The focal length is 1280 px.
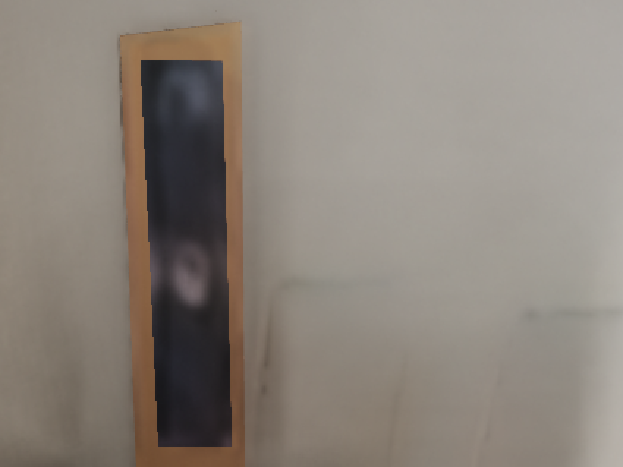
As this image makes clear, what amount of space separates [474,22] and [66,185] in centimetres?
5.8

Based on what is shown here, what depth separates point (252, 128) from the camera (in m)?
0.170

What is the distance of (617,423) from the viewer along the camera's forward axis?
0.611 ft

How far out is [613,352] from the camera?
7.19 inches

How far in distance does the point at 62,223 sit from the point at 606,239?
2.92 inches

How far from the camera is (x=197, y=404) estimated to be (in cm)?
18.0

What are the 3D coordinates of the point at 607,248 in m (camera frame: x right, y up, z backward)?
(0.040, -0.002, -0.177)

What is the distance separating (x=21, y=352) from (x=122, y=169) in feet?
0.101

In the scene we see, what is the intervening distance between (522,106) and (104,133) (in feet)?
0.181

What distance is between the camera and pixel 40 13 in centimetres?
16.4

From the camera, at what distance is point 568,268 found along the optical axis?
7.02 inches

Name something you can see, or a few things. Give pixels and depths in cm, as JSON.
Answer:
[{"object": "tan strip", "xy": [170, 215], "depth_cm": 17.1}]

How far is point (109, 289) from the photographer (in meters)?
0.176

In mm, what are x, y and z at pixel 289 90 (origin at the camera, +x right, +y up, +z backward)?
(-3, 19, -168)

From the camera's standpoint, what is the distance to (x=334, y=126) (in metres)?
0.170
